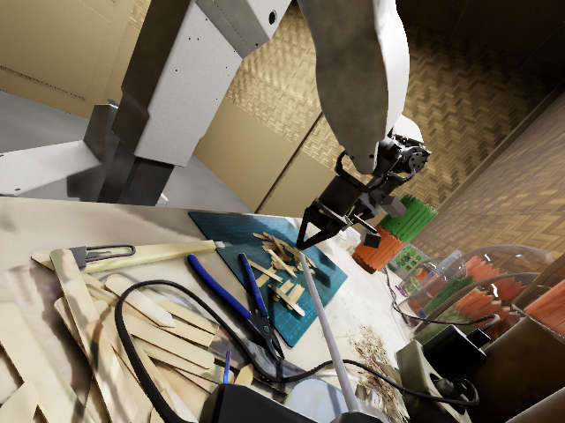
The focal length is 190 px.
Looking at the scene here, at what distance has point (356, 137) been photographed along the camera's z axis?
0.900 feet

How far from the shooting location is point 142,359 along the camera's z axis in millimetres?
117

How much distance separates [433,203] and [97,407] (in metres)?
2.163

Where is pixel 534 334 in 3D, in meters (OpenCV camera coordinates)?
(0.283, 0.138, 0.214)

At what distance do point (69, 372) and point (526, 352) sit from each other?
1.324 ft

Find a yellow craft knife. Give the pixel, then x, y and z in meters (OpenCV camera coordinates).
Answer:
(115,256), at (-0.136, 0.037, 0.156)

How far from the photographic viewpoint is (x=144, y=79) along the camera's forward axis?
1.582 feet

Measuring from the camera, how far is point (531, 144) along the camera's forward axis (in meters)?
1.150

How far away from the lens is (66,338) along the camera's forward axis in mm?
111

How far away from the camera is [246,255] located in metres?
0.283

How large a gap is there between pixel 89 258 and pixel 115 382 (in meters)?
0.089

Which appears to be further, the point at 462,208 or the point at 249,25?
the point at 462,208

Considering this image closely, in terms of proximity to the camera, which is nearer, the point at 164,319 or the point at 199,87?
the point at 164,319

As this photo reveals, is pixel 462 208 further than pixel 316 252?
Yes

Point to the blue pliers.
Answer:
(267,335)

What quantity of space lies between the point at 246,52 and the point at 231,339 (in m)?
0.697

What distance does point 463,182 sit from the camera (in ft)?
5.203

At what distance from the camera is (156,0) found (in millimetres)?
459

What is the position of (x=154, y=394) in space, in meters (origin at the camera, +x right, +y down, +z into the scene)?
(-0.053, 0.076, 0.079)
